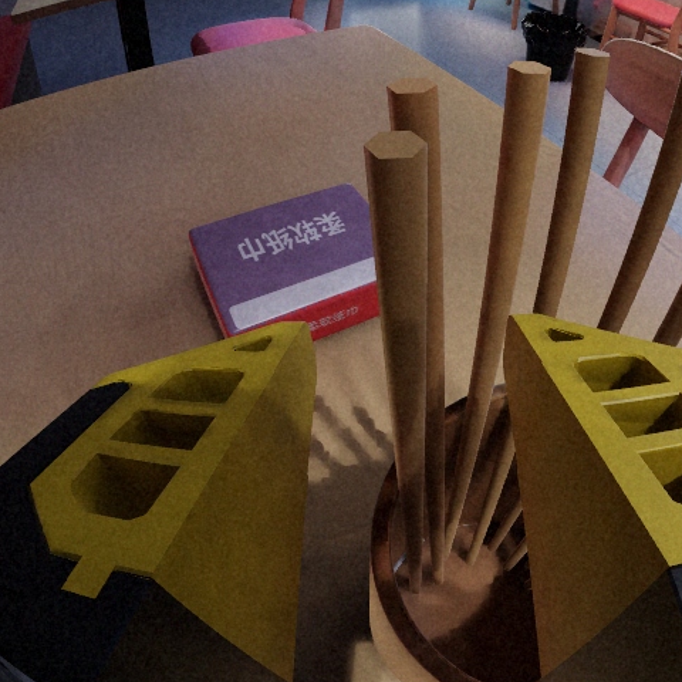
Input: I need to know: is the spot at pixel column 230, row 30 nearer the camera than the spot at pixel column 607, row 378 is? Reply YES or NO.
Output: NO
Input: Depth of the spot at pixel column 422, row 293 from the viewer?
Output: Approx. 78 mm
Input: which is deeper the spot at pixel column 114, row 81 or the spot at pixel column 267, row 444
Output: The spot at pixel column 114, row 81
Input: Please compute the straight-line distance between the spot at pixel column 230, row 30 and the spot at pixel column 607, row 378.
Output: Approx. 1740 mm
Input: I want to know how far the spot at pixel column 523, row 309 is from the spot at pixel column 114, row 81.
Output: Approx. 571 mm
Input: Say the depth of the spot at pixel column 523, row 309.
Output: Approx. 345 mm
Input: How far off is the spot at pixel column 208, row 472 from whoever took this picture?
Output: Approx. 55 mm
